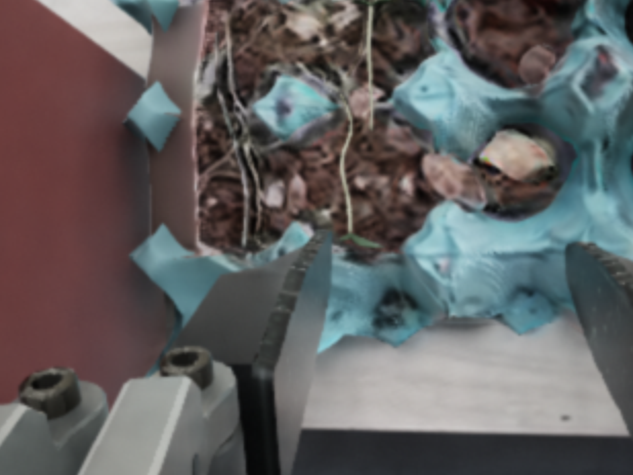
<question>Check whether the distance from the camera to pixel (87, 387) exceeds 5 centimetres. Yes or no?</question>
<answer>yes</answer>
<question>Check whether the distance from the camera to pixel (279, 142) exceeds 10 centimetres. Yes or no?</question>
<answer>yes</answer>
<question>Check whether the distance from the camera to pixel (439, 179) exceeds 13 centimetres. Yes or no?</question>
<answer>yes</answer>
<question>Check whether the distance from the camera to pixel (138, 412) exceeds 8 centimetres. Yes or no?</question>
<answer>no</answer>
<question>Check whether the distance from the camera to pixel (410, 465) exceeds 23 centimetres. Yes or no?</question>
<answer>yes</answer>
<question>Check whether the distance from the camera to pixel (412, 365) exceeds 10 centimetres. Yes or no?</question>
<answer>yes</answer>
